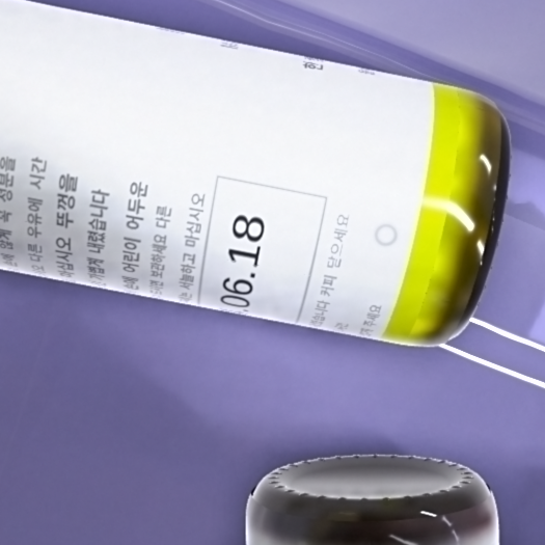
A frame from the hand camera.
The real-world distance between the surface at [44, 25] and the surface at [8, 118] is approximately 0.01m.
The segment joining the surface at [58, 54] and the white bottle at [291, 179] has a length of 0.02m.
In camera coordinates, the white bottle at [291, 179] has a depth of 0.09m.
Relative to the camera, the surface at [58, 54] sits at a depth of 0.09m.
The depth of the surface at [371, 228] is 0.09m.
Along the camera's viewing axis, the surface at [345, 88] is 0.09m out.
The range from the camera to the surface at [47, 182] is 0.09m.
